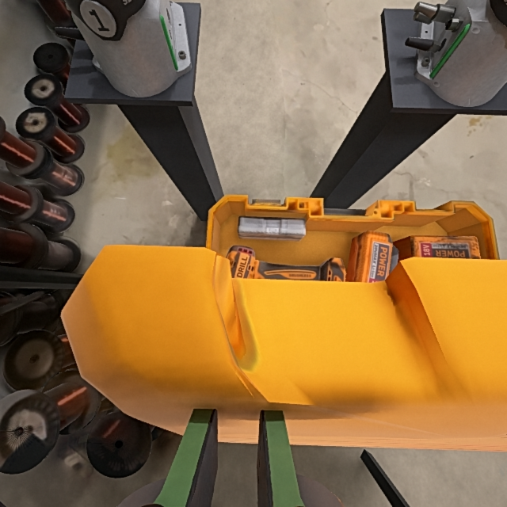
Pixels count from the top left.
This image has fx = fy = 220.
| nearer to end effector the spot at x=380, y=238 vs the spot at x=318, y=272 | the spot at x=318, y=272 |
| the spot at x=319, y=261 L/R of the jaws | right |
| wrist frame vert delta from the gripper's centerline to the spot at x=319, y=261 | up: 8.3 cm |
| jaw tips to the spot at x=319, y=261 forward along the tool axis | 35.1 cm |
